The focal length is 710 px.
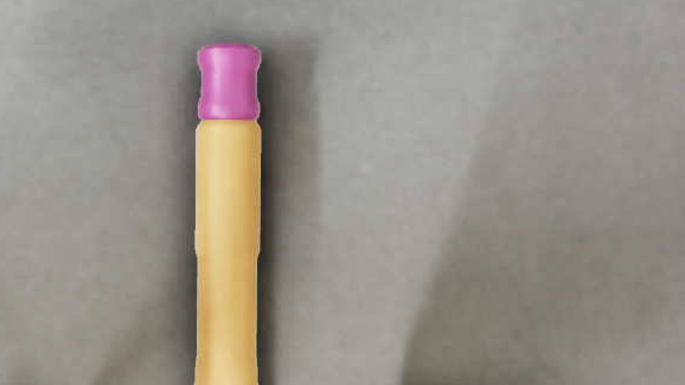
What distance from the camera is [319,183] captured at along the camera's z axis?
9.3 centimetres

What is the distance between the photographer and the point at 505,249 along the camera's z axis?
0.099 m

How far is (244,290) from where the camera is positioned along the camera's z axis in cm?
8.4

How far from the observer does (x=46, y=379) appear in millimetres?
87

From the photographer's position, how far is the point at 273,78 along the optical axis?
0.091 m

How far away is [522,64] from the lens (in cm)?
9.8

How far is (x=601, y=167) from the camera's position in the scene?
101 mm

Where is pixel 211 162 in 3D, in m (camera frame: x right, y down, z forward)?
(-0.016, -0.004, 0.082)

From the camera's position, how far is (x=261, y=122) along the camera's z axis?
91 mm

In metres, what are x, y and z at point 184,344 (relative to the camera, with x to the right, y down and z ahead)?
(-0.021, 0.020, 0.090)

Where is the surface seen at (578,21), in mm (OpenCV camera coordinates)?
(29, -22, 99)

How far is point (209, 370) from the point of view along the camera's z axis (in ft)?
0.276
